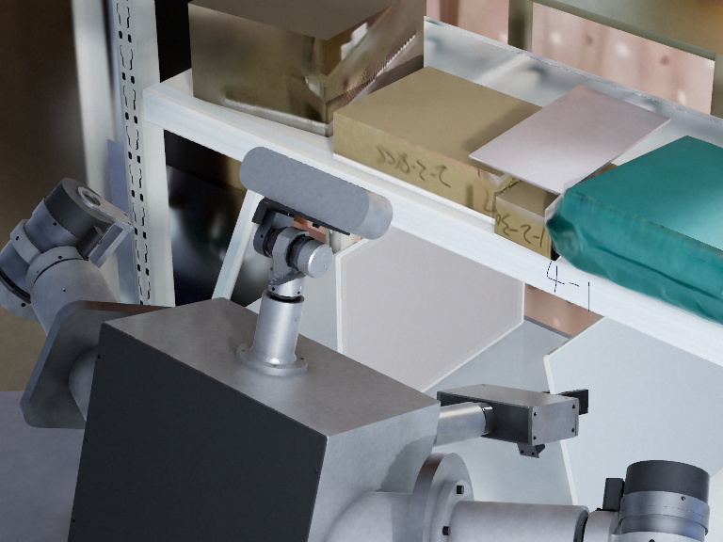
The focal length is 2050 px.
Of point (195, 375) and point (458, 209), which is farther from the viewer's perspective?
point (458, 209)

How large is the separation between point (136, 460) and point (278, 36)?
775mm

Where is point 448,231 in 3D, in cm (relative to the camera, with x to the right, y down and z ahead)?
(10.3, -4.6, 242.0)

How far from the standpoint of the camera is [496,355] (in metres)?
2.917

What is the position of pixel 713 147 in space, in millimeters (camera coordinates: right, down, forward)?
(405, -143, 2364)

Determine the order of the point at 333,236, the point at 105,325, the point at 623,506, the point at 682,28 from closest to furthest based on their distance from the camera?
the point at 623,506
the point at 105,325
the point at 682,28
the point at 333,236

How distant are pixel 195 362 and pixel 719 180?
0.706 meters

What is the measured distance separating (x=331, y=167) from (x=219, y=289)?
0.541m

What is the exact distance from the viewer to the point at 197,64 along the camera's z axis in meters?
2.653

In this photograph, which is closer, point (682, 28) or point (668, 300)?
point (668, 300)

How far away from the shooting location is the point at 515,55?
2784mm

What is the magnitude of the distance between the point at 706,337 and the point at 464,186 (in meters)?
0.354

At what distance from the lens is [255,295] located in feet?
12.153

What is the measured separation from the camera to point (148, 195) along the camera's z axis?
2.782 m

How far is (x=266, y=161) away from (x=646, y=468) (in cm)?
45.1

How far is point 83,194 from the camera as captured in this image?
2.221 metres

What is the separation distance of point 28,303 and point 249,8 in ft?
1.852

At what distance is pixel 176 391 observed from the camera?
1.903 m

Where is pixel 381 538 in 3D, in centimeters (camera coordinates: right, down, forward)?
(1.8, 23.9, 183.0)

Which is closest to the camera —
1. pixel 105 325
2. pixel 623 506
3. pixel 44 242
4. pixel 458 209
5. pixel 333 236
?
pixel 623 506

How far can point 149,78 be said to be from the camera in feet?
8.869

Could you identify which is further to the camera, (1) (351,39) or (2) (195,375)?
(1) (351,39)

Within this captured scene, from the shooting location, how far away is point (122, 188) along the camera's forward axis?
151.23 inches
